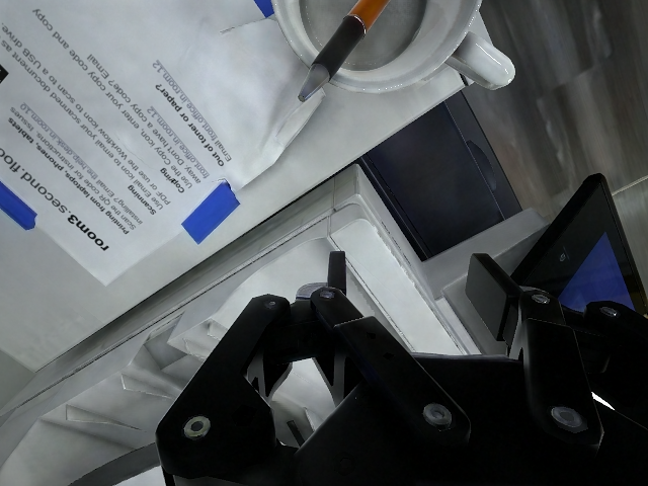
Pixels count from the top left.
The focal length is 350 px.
Does the gap between the lens and the writing instrument at (x=338, y=49) exceed 300 millimeters?
No.
Depth to the surface at (x=258, y=49), please. Use millimeters. Tell me briefly.
The distance between the lens and the surface at (x=258, y=49) is 239 millimeters.
Measured from the camera, is the surface at (x=511, y=284) farther than the surface at (x=216, y=311)?
No.
